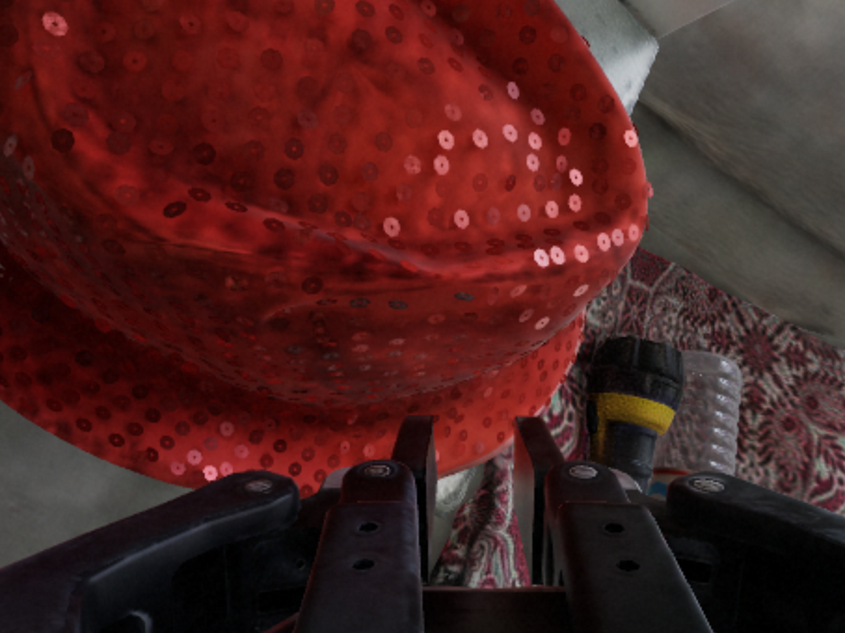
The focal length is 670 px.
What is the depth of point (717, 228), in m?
0.622
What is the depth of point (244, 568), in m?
0.101
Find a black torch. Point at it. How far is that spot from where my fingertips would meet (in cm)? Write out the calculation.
Where the fingertips would meet: at (472, 456), depth ≈ 15.6 cm
Black torch: at (648, 371), depth ≈ 47.2 cm
Ahead = object depth - fingertip depth = 47.2 - 15.6 = 31.6 cm
Right of the fingertips ≈ 13.3 cm
Down from the fingertips ≈ 1.1 cm
Total distance = √(ahead² + right² + down²) = √(31.6² + 13.3² + 1.1²) = 34.3 cm
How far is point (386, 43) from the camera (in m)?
0.162
